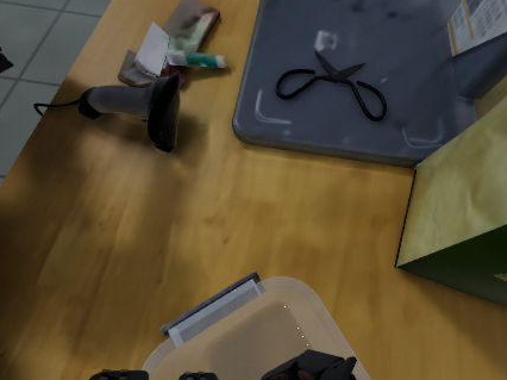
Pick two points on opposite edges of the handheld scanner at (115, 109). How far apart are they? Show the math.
Actual span ≈ 15.6 cm
Edges: (78, 108), (178, 112)
Apparent span = √((178 − 78)² + (112 − 108)²) = 100 px
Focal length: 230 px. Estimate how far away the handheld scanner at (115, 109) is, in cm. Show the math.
Distance from the camera = focal length × actual span ÷ apparent span = 230 × 15.6 ÷ 100 = 35.9 cm
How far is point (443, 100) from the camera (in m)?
0.427
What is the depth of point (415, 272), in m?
0.329
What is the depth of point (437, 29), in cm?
48.9
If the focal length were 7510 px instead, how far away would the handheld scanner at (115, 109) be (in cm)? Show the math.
Distance from the camera = focal length × actual span ÷ apparent span = 7510 × 15.6 ÷ 100 = 1171.6 cm
